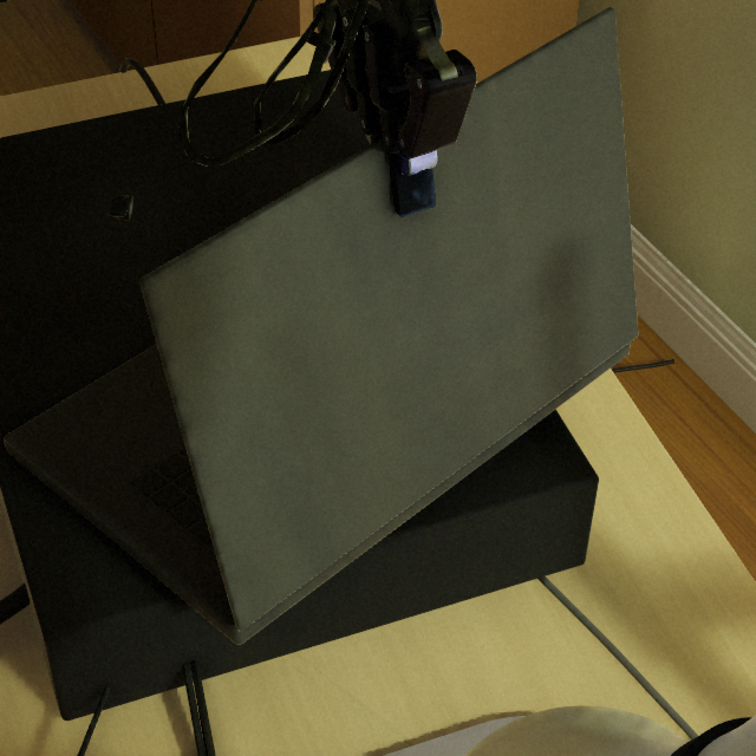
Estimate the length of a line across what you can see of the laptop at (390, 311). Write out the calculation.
True span ≈ 38.8 cm
Endpoints: (99, 529), (624, 136)
Apparent span = √((624 - 99)² + (529 - 136)²) = 656 px
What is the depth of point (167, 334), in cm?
77.4
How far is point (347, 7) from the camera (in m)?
0.820
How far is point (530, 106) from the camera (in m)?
0.899
